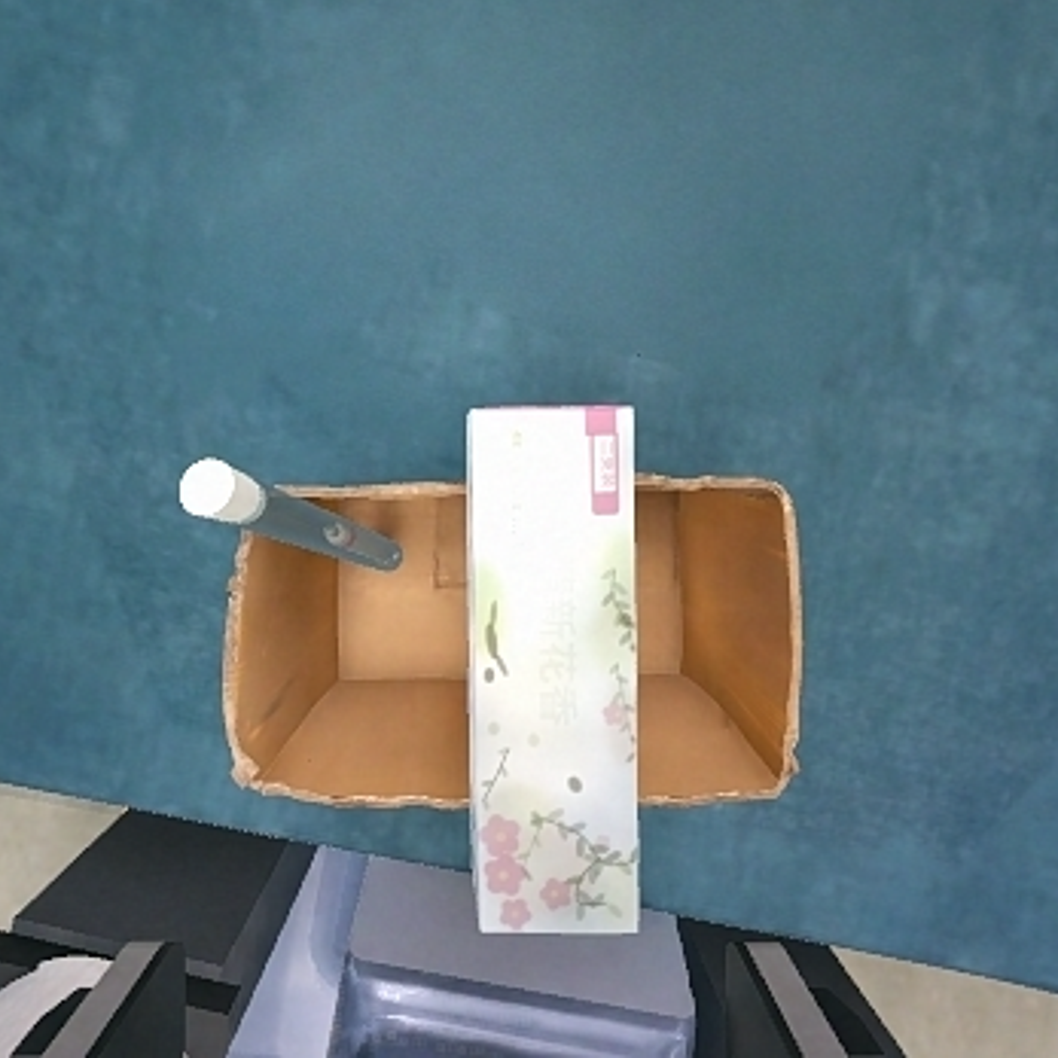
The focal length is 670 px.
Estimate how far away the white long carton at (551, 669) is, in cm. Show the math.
Actual span ≈ 18.9 cm
Edges: (549, 409), (555, 932)
Apparent span = √((555 - 549)² + (932 - 409)²) = 523 px
Depth = focal length × actual span / apparent span = 670 × 18.9 / 523 = 24.2 cm
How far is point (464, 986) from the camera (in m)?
0.49
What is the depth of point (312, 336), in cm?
44.4
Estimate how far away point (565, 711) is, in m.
0.24
